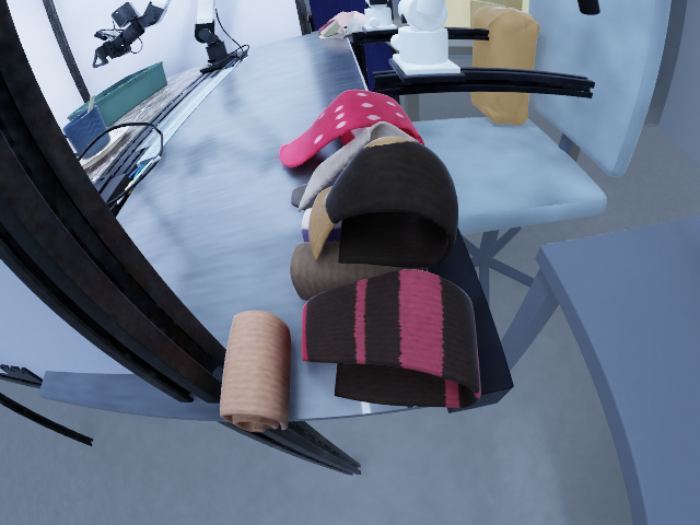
Query: Who's closer to the camera, the rolled pinkish-beige sock seen at 261,405 or the green compartment box seen at 115,107? Tell me briefly.
Result: The rolled pinkish-beige sock is nearer the lens.
Query: I want to know how far the green compartment box seen at 115,107 is from the rolled pinkish-beige sock seen at 261,405. Tell me briefly.
Result: They're about 931 millimetres apart.
Query: Between the spot at 109,254 and the spot at 464,68, which is nearer the lens? Tell me briefly.
Result: The spot at 109,254, it seems.
Query: Camera distance of the spot at 403,189? Tell me briefly.
Result: 113 millimetres.
Query: I need to know: is the spot at 139,109 nearer the camera than the spot at 398,193 is?
Result: Nope.
